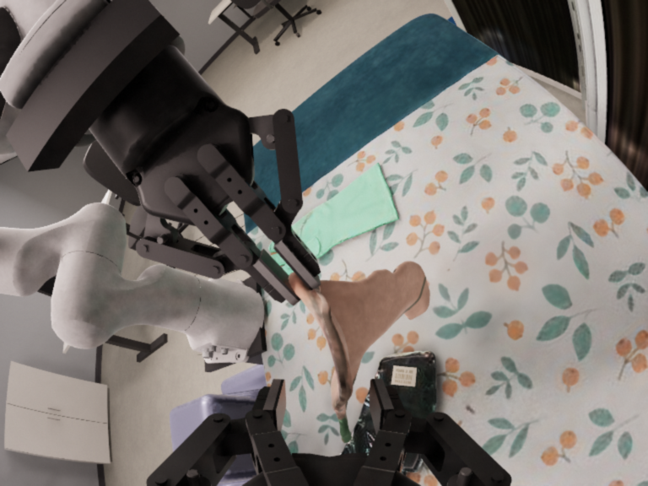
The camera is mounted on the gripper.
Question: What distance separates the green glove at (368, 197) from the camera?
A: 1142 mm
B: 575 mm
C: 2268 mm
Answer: B: 575 mm

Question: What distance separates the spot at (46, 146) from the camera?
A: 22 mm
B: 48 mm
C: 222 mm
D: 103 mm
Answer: D: 103 mm

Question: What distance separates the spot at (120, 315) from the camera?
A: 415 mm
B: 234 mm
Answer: A: 415 mm

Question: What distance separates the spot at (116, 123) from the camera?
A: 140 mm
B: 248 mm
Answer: A: 140 mm

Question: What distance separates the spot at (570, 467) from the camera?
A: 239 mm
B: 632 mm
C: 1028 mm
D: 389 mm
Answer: A: 239 mm

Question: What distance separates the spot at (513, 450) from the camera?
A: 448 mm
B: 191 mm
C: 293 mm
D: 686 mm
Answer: C: 293 mm

